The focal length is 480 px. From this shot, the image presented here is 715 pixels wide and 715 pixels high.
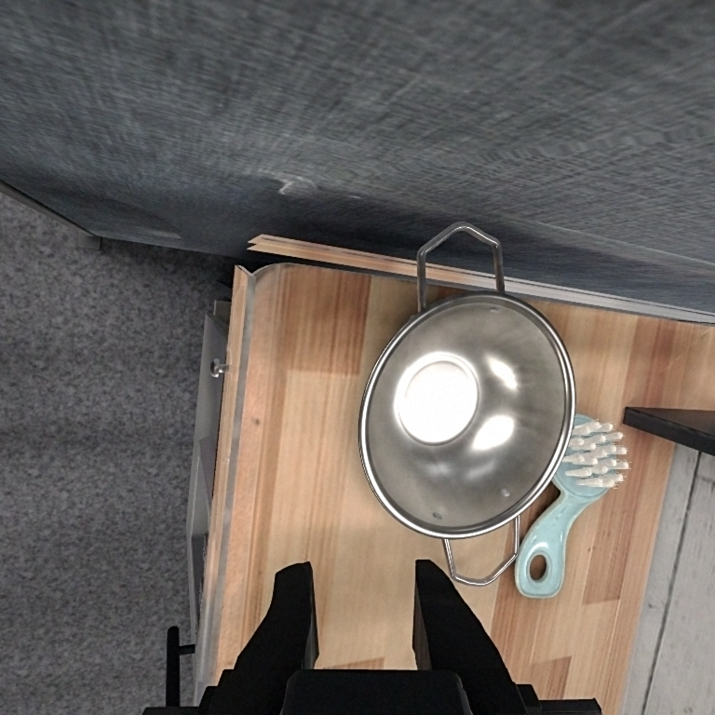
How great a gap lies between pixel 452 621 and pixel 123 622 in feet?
2.773

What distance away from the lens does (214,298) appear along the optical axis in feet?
2.447

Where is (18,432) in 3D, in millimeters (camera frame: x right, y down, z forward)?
(-484, 107, 678)

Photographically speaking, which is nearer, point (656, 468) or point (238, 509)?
point (238, 509)

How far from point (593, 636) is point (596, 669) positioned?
0.024m

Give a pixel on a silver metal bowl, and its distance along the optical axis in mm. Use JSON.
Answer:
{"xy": [457, 408], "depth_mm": 216}

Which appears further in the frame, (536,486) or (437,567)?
(536,486)

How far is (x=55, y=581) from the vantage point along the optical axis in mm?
724

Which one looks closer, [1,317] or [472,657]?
[472,657]

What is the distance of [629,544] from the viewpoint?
0.902 ft

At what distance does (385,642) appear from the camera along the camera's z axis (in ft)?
0.734

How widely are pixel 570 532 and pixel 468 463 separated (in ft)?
0.291

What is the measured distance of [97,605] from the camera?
2.465 feet

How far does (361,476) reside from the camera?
0.206 metres

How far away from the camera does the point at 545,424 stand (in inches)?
8.24

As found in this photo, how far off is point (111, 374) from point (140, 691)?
541 millimetres

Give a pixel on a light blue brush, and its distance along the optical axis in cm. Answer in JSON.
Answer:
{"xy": [586, 450], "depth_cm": 22.3}

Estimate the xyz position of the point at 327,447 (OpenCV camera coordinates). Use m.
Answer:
(-0.013, 0.037, 0.198)

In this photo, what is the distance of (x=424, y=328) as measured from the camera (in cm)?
19.5
